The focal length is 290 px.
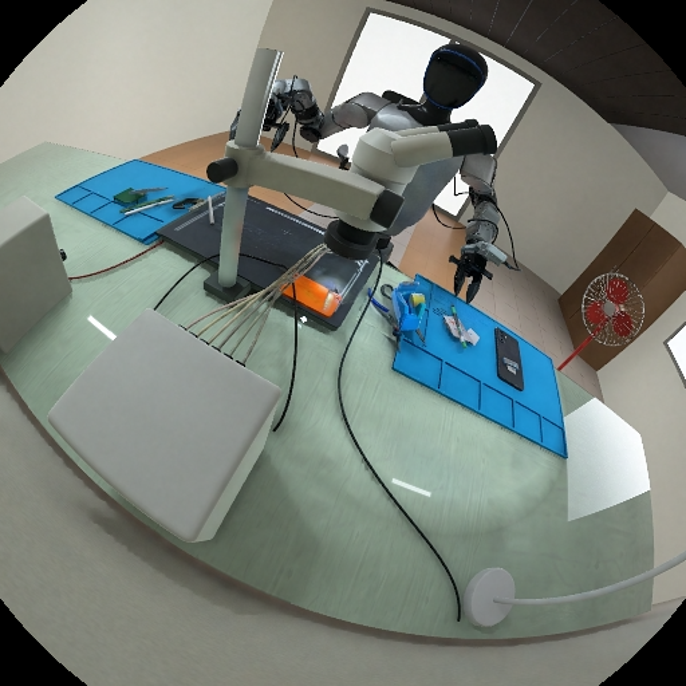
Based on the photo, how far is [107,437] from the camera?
0.141 metres

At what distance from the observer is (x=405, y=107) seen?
0.461 m

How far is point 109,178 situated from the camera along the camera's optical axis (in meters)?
0.529

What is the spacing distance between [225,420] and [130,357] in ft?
0.294

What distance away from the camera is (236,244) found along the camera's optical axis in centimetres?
36.8

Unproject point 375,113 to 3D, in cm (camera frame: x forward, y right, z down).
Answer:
(46.9, 6.7, -46.7)

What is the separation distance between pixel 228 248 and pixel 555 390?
0.754m

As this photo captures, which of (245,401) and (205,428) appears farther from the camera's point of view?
(245,401)

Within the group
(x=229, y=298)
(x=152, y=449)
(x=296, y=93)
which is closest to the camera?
(x=152, y=449)

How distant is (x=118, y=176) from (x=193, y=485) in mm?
852

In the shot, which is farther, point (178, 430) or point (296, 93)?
point (296, 93)

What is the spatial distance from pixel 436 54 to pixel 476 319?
56.9 centimetres

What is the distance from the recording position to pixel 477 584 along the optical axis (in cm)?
25.9

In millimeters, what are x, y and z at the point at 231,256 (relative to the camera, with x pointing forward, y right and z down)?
(378, -156, -120)

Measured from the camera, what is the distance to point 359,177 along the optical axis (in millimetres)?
311

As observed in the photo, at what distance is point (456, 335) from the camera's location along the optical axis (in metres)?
0.546

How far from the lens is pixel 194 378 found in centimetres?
19.1

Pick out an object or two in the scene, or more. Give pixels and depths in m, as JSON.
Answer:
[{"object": "standing fan", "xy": [618, 287], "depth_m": 1.060}, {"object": "blue silicone mat", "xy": [477, 379], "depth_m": 0.504}, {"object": "microscope", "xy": [374, 192], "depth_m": 0.293}, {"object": "light grey box", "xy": [135, 420], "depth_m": 0.157}, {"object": "blue tape dispenser", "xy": [409, 320], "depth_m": 0.486}]
